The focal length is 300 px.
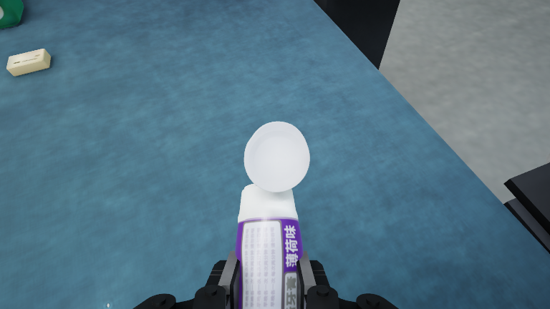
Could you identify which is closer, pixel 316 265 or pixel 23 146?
pixel 316 265

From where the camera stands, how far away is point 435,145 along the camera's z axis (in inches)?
11.87

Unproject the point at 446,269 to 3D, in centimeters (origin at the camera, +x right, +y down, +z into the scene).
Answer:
(13.5, 9.0, 23.9)

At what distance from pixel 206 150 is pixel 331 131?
5.16 inches

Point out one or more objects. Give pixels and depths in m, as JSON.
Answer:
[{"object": "purple toothpaste tube", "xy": [266, 244], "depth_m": 0.145}, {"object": "small cream eraser block", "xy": [25, 60], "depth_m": 0.379}]

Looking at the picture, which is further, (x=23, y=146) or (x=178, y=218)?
(x=23, y=146)

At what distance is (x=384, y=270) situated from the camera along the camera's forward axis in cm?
24.0

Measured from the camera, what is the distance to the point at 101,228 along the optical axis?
0.886 ft

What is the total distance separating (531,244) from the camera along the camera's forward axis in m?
0.246

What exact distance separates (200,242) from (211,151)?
0.093 meters

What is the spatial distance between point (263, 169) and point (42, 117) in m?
0.331

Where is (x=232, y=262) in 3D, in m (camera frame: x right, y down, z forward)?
(-0.021, 0.052, 0.147)

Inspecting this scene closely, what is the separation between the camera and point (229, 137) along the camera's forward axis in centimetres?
31.8

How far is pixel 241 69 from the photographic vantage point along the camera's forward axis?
374 millimetres

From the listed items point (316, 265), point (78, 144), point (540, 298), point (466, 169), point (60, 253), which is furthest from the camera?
point (78, 144)

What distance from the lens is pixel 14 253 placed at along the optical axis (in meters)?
0.261

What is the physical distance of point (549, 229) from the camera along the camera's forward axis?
0.250 m

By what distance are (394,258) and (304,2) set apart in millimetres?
371
